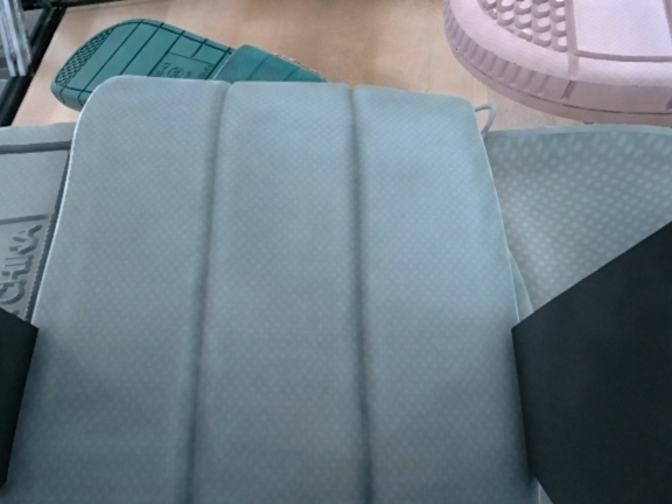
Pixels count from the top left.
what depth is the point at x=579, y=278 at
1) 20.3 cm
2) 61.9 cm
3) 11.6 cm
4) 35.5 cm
3
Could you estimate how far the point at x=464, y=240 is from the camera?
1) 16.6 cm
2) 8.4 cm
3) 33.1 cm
2
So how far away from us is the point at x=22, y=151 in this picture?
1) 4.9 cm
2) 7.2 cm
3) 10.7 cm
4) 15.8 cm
3
